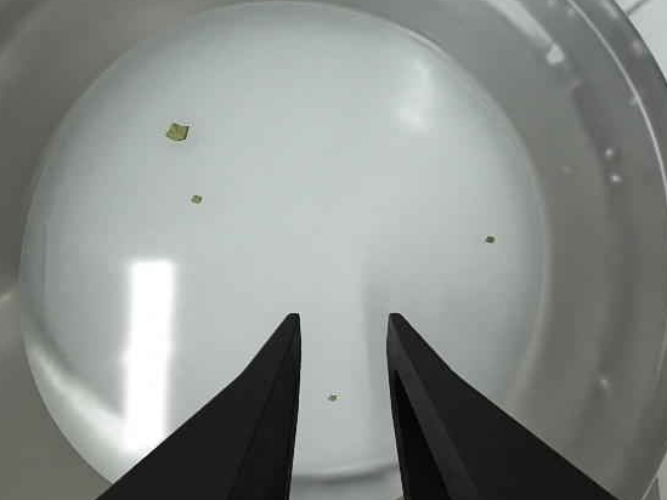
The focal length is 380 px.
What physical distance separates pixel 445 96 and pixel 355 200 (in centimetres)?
5.9

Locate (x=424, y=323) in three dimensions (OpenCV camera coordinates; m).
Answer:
(0.037, 0.030, 0.158)

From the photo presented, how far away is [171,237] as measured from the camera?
0.158 m

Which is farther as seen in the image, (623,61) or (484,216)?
(484,216)

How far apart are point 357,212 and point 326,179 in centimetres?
1.9

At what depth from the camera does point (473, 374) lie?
0.159 metres

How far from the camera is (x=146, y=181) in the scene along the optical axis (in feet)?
0.525

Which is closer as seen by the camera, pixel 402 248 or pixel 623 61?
pixel 623 61

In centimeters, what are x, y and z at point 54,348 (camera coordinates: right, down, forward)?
(-11.2, 3.9, 15.5)

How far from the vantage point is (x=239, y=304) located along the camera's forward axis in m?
0.155

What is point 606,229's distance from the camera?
13.4cm

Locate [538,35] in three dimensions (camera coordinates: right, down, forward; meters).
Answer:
(0.070, -0.073, 0.128)

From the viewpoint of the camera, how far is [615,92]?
0.394ft

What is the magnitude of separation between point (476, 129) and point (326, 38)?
7.5 cm

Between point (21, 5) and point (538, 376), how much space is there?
0.746 feet

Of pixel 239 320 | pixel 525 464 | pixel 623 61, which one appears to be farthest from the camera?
pixel 239 320

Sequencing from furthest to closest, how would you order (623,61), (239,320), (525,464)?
(239,320) > (623,61) > (525,464)

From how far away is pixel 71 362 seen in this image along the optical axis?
0.154 metres

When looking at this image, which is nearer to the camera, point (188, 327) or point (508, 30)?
point (508, 30)

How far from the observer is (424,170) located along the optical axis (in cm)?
16.0

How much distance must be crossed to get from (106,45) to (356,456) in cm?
19.5

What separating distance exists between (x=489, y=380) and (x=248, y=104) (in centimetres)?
15.2

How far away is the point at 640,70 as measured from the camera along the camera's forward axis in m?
0.115
